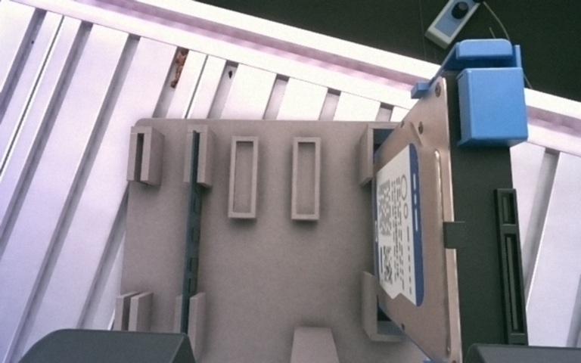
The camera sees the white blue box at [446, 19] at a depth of 110 cm.
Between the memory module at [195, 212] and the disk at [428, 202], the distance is 16 cm.
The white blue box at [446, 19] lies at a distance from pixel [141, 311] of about 113 cm.
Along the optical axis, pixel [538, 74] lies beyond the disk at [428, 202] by 96 cm.
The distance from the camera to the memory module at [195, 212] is 26 cm.
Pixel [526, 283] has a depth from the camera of 27 cm.
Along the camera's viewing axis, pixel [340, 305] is 26 cm out.
